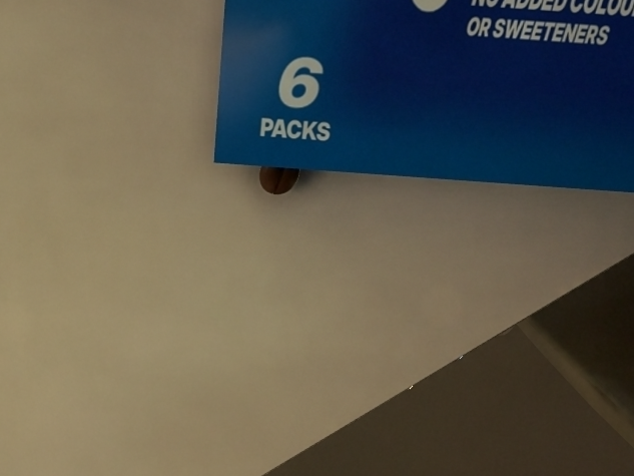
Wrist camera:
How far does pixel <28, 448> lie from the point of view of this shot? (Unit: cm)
Somewhere near 15.4 cm.
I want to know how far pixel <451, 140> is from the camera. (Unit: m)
The camera is 0.105 m from pixel <451, 140>.
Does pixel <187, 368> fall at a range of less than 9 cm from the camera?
no
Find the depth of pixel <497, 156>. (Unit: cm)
The camera is 10.7 cm from pixel <497, 156>.
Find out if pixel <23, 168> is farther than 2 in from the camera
yes
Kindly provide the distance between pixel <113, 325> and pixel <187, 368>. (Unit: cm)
I'd say 2.0 cm.
